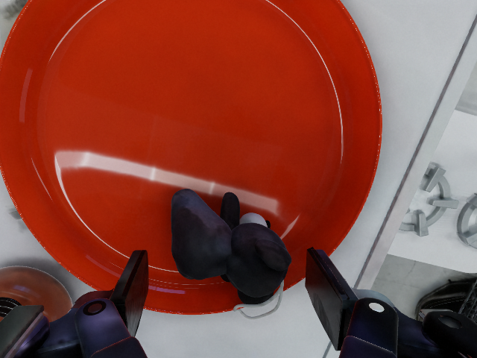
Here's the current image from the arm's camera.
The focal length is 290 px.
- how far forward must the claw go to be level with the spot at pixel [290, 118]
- 0.9 inches.
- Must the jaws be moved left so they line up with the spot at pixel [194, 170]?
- Yes.
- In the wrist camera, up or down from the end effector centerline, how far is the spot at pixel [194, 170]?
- 1.6 inches up.
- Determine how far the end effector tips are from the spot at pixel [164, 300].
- 1.9 inches.
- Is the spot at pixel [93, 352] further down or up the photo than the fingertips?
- Down.
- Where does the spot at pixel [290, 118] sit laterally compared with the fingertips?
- 1.3 inches right.
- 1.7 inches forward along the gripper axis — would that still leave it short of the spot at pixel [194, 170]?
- No.
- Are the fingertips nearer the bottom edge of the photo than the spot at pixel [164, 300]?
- No.
